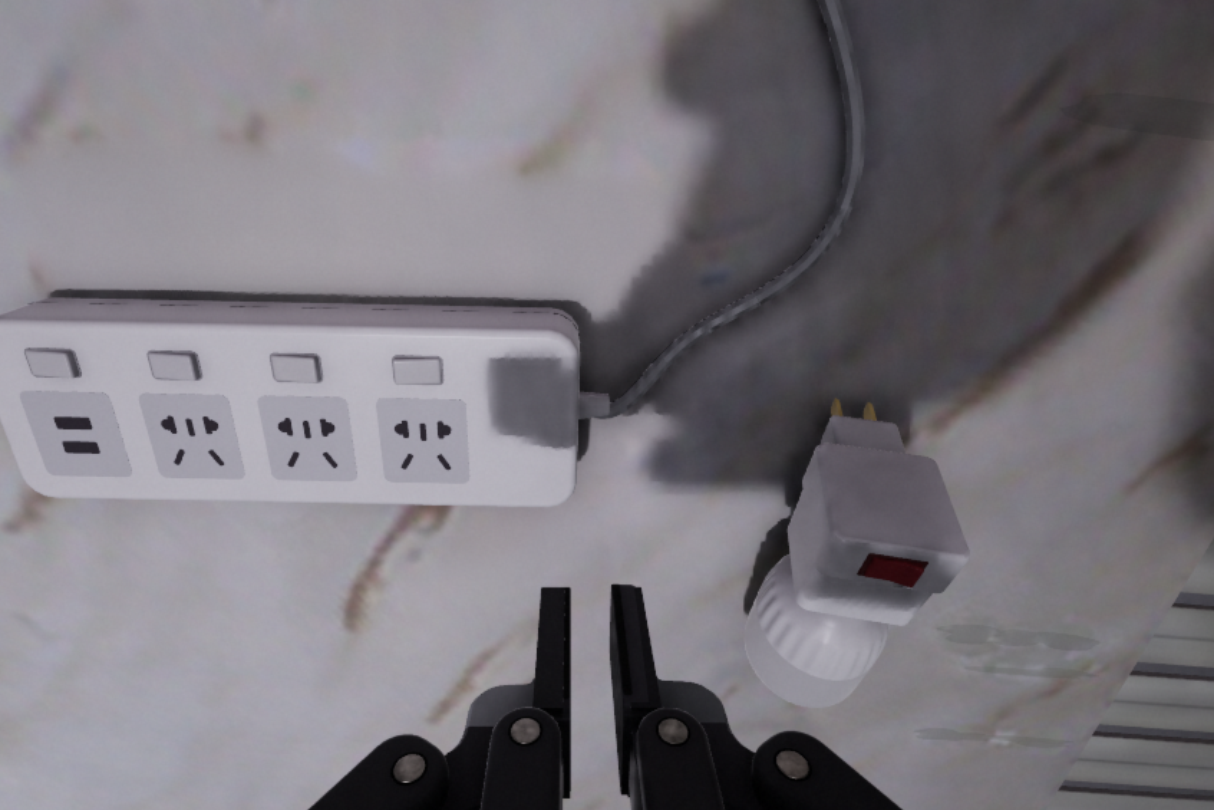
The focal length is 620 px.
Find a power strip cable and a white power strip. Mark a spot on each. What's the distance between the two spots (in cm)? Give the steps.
Power strip cable: at (841, 33), depth ≈ 19.5 cm
White power strip: at (310, 405), depth ≈ 21.9 cm
Difference in the image plane ≈ 21.4 cm
Depth difference = 21.9 − 19.5 = 2.4 cm
Distance = √(difference in the image plane² + depth difference²) = √(21.4² + 2.4²) = 21.5 cm
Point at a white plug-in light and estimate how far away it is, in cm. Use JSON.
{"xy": [878, 536], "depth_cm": 19.0}
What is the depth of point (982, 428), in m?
0.257
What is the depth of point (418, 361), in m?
0.211
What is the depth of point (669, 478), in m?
0.267
